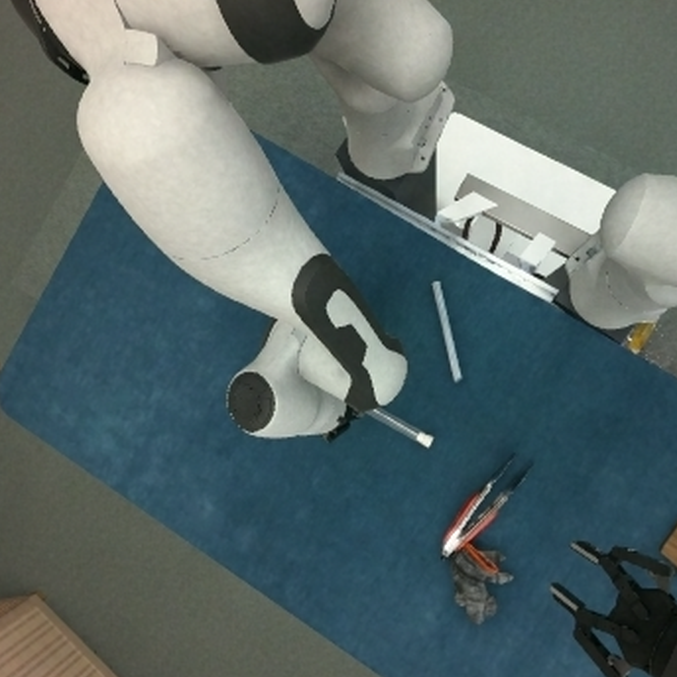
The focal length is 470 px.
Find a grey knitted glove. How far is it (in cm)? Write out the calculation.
Position in the image: (463, 563)
Edge pixels: (462, 606), (490, 549)
Apparent size = √((490 − 462)² + (606 − 549)²) = 64 px
True size ≈ 11.3 cm
Distance from the camera = focal length × true size / apparent size = 470 × 11.3 / 64 = 83.0 cm
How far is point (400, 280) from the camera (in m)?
0.890
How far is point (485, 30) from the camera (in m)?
1.640
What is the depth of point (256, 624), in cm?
164.4
